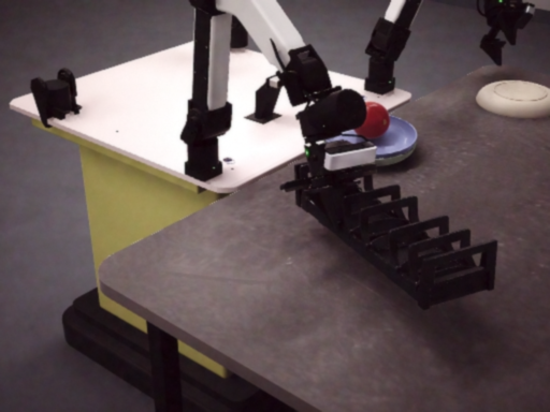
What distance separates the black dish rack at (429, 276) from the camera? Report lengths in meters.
1.11m.
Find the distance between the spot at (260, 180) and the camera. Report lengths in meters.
1.63m.
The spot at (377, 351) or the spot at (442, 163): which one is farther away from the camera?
The spot at (442, 163).
